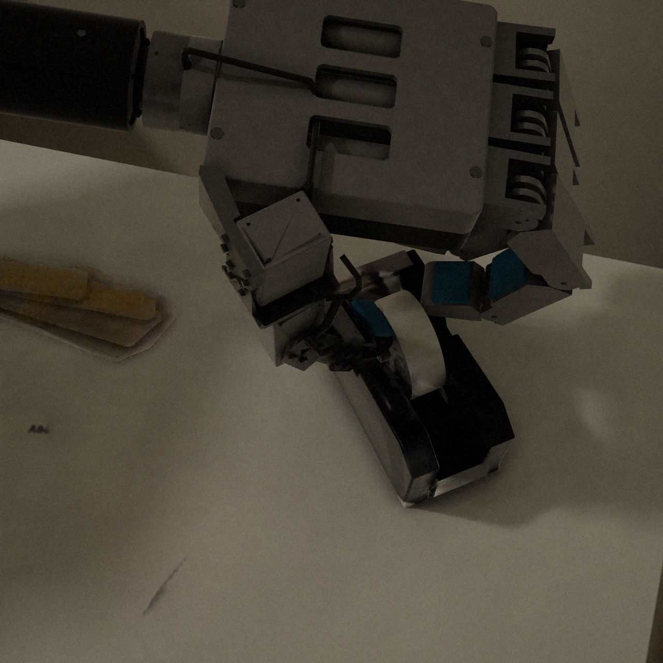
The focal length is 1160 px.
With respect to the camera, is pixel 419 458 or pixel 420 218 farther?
pixel 419 458

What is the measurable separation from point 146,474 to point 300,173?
9.09 inches

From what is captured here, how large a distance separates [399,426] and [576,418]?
0.393 ft

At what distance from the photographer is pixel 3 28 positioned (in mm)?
464

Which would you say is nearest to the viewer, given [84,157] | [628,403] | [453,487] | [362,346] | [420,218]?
[420,218]

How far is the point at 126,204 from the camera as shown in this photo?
0.743 metres

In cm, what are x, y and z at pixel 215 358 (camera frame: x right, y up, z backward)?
(-6.6, -1.5, -66.6)

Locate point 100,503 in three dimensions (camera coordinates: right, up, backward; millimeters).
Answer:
(-122, -91, -614)

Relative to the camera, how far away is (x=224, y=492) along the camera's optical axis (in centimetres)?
61.3

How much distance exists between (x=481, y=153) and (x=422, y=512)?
0.210 m

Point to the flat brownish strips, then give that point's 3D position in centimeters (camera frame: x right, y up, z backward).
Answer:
[77,317], at (-15.0, 0.8, -68.4)

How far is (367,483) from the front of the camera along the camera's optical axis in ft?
2.005

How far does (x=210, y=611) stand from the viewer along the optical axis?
57.4 centimetres

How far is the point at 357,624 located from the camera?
0.565 metres

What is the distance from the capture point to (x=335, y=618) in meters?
0.567

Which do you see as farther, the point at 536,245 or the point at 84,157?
the point at 84,157

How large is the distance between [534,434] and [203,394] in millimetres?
184

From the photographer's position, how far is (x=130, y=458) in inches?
24.78
